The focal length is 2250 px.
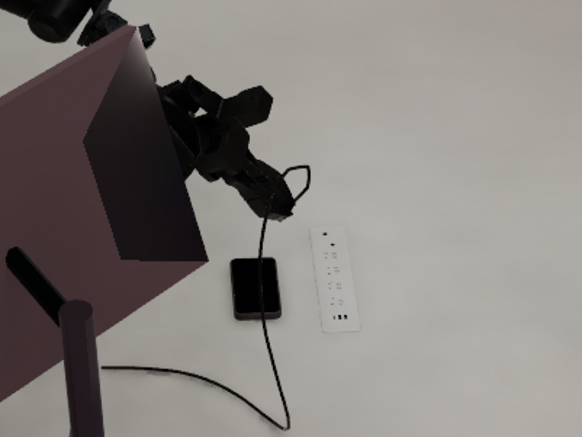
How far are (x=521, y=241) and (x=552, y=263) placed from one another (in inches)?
3.05

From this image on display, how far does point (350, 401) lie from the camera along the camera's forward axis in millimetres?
3550

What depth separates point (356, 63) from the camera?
4.345m

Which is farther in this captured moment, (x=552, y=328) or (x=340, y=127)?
(x=340, y=127)

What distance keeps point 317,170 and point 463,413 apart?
2.275ft

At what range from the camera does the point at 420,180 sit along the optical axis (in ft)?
13.232

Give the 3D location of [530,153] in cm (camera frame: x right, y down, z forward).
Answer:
(43.8, -12.0, 410.6)

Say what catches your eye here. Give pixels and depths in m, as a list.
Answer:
- white usb socket panel (334, 317): 3.714 m

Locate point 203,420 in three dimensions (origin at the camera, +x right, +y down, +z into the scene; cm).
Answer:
(-13.6, 31.4, 351.2)

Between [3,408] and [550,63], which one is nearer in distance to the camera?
[3,408]

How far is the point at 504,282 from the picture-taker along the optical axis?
379.8 centimetres

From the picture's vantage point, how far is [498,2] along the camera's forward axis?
453.3cm

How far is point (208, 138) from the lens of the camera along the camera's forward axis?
10.753 ft

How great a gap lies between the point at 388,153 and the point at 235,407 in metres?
0.748

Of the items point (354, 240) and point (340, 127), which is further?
point (340, 127)

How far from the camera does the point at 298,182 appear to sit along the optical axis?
158.52 inches

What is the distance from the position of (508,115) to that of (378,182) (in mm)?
333

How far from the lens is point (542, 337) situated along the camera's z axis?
3680 millimetres
